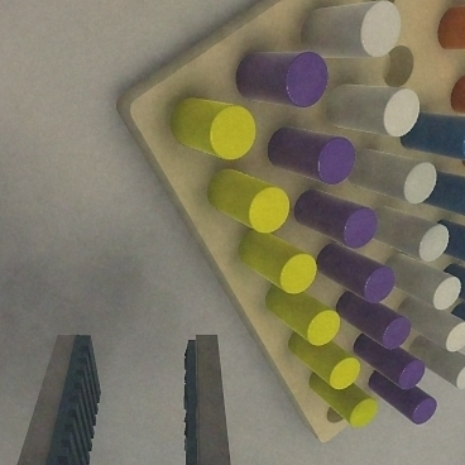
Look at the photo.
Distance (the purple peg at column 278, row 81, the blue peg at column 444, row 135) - 8 cm
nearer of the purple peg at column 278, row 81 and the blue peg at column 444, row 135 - the purple peg
